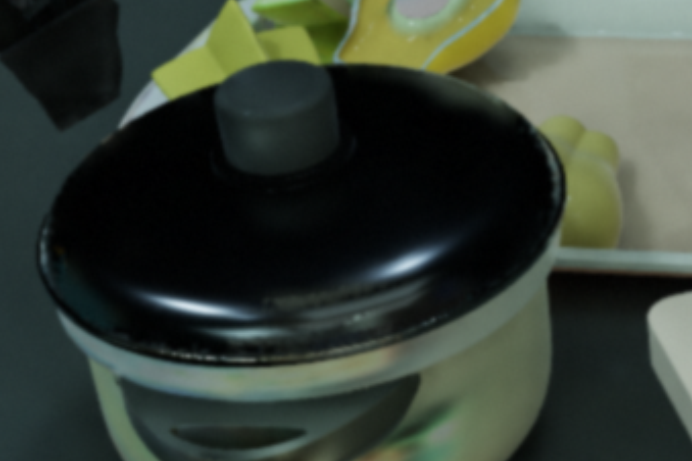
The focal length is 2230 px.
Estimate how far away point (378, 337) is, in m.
0.46
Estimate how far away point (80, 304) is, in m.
0.48
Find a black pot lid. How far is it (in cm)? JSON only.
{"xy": [213, 182], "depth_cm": 49.3}
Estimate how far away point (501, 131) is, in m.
0.50
